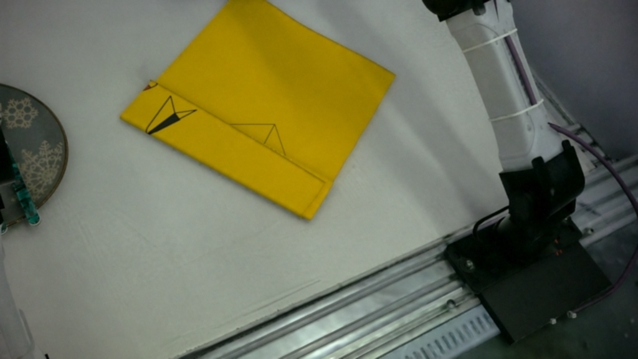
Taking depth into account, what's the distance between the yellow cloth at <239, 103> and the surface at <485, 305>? 0.416 metres
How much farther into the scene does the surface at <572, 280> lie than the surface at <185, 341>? 0.149 metres
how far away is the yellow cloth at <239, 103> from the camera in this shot 0.944 metres
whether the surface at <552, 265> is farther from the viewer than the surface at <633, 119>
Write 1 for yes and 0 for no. 0
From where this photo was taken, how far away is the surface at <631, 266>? 0.860 metres
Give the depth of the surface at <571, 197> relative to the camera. 0.818 metres
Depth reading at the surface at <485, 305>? 0.858 metres
